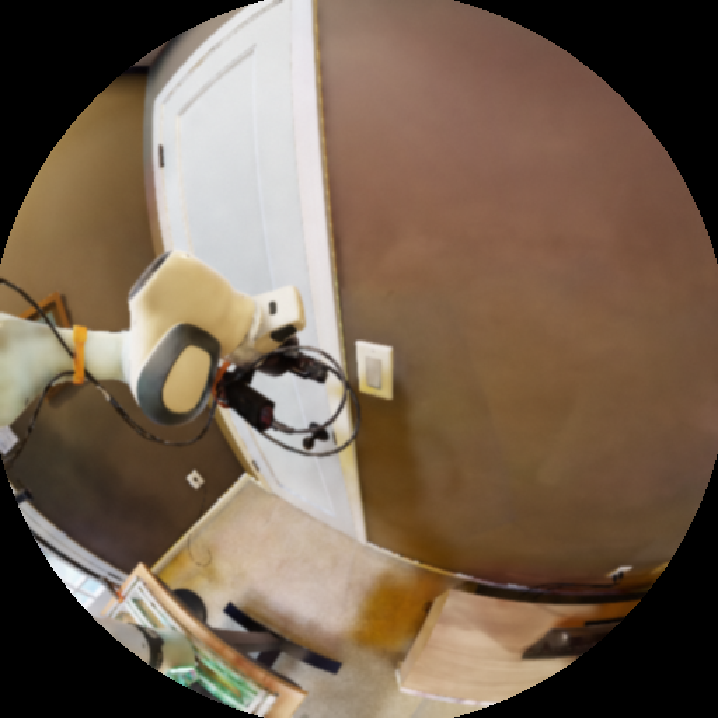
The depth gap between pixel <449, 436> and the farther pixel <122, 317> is 21.4 centimetres.
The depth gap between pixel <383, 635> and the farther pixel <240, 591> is 17.4 centimetres.
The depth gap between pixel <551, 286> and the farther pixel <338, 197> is 8.4 centimetres.
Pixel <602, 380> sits 27.3 centimetres from the camera.
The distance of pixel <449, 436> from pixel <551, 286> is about 34.4 centimetres.
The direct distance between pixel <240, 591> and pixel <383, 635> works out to 75.4 centimetres.
